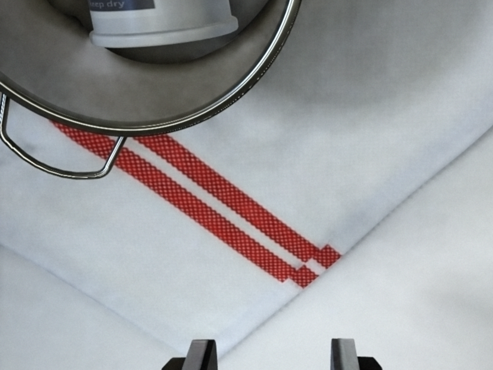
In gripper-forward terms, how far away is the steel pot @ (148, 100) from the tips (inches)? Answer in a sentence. Depth-wise, along the approach, the steel pot @ (148, 100) lies in front of the fingers by 1.3 inches.
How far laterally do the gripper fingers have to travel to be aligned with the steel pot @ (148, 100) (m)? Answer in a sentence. The TCP must translate sideways to align with the steel pot @ (148, 100), by 0.038 metres left.
